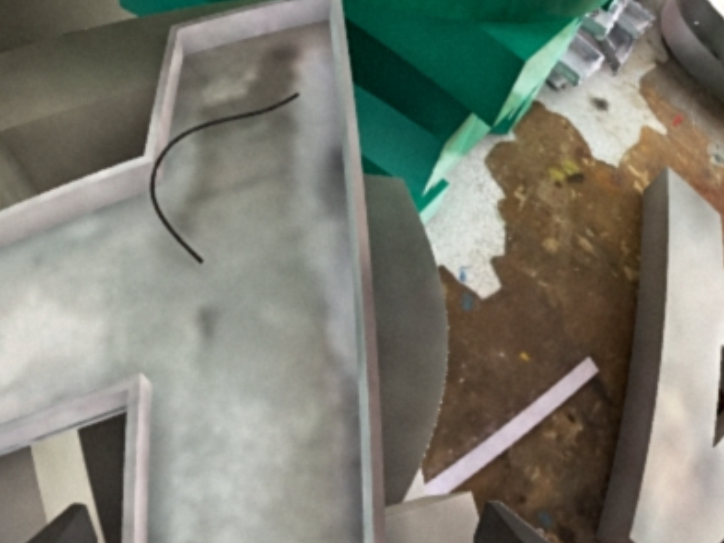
Which is at less depth: the white strip near (579, 376) or the surface at (363, 433)? Reply in plain English.
=> Checking the white strip near (579, 376) against the surface at (363, 433), the one with less depth is the surface at (363, 433).
What's the depth of the silver metal letter near (704, 461) in this frame? Reply in plain English.
=> The distance from the camera to the silver metal letter near (704, 461) is 39.2 cm.
From this vantage point, how far off is the surface at (61, 475)? Reply in plain English.
=> The distance from the camera to the surface at (61, 475) is 15.6 cm.
I'm checking: the surface at (48, 346) further than 40 cm from the camera? (yes/no)
=> no
How much extra depth does the surface at (354, 140) have over the surface at (312, 475)? Reply in plain English.
=> The front-to-back separation from the surface at (312, 475) back to the surface at (354, 140) is 3.1 cm.
What's the depth of the surface at (153, 380) in this frame? Reply in plain English.
=> The distance between the camera and the surface at (153, 380) comes out to 15.2 cm.
